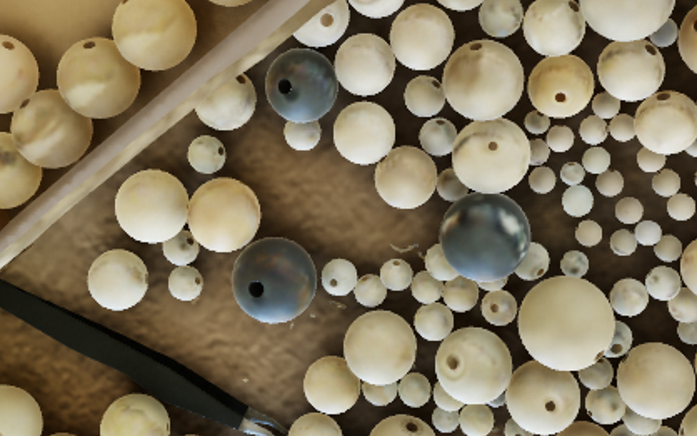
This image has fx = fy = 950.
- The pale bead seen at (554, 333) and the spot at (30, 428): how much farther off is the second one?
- 0.054 metres
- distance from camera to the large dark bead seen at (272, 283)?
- 0.301 metres
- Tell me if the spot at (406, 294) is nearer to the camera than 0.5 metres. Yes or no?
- Yes
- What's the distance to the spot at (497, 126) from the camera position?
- 0.284 metres
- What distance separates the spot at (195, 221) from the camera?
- 0.303 metres
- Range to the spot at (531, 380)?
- 0.309 metres
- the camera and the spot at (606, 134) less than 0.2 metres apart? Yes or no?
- No
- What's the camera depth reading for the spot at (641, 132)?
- 0.281 metres
